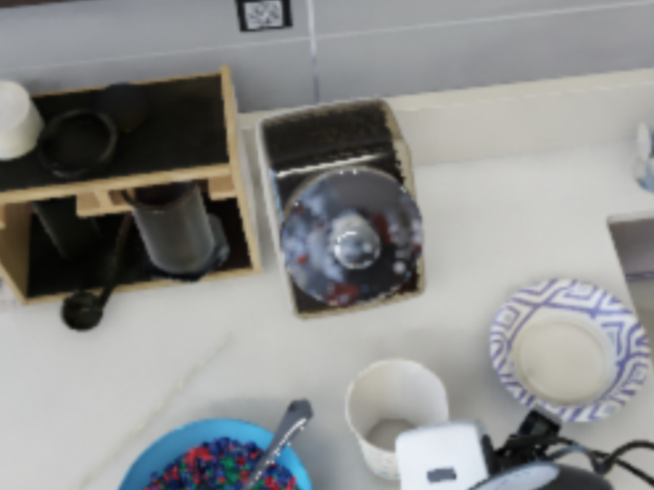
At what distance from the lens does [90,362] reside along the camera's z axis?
934mm

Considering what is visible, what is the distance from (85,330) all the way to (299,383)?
22.3cm

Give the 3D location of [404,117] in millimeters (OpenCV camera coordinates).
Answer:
(83, -135, 968)

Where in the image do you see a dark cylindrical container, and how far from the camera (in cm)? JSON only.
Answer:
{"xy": [175, 230], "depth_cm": 87.2}

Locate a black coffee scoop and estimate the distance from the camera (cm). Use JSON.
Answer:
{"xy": [77, 320], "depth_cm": 95.5}

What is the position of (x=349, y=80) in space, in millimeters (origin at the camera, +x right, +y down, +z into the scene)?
(23, -169, 941)

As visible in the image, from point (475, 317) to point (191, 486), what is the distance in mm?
332

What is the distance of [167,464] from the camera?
83.6 centimetres

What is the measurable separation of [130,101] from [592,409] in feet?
1.69

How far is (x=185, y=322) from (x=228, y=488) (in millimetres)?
197

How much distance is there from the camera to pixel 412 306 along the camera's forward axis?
0.95 meters

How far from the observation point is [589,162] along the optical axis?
104.0 cm

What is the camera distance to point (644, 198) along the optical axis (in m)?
1.01

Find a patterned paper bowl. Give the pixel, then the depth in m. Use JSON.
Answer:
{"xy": [560, 346], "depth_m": 0.918}

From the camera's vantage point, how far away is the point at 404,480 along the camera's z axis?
633 mm

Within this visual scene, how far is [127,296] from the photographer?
0.97 metres

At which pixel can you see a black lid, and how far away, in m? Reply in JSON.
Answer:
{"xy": [93, 143], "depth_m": 0.830}

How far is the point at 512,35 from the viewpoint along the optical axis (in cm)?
91.2
